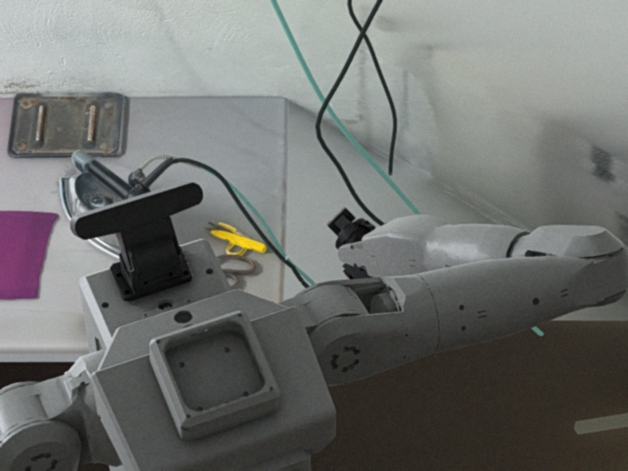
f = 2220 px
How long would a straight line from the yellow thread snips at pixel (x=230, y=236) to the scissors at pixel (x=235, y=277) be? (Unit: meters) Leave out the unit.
0.09
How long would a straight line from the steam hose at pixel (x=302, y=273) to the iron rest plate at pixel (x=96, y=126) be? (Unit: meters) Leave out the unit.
0.51
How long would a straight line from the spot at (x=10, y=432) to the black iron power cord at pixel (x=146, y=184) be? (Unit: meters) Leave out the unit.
1.15
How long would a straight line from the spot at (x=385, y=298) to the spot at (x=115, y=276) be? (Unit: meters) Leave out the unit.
0.38
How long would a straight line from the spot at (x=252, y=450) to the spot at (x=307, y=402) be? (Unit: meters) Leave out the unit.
0.09
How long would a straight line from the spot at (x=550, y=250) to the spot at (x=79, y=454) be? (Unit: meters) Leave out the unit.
0.75
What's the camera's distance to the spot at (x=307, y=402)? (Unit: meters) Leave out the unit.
2.75
